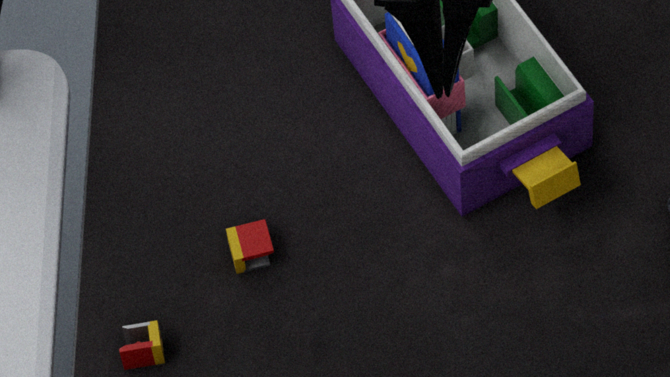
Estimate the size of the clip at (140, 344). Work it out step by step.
Actual size ≈ 2.9 cm
Opposite edges: (119, 348), (162, 341)
Size in the image = √((162 - 119)² + (348 - 341)²) = 44 px
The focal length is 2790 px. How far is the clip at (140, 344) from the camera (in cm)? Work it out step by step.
Depth = focal length × actual size / size in the image = 2790 × 2.9 / 44 = 183.9 cm
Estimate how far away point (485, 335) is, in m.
1.89
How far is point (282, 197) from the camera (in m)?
1.95
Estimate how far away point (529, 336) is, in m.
1.88
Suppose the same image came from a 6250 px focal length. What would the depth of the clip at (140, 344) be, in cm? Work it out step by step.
Depth = focal length × actual size / size in the image = 6250 × 2.9 / 44 = 411.9 cm
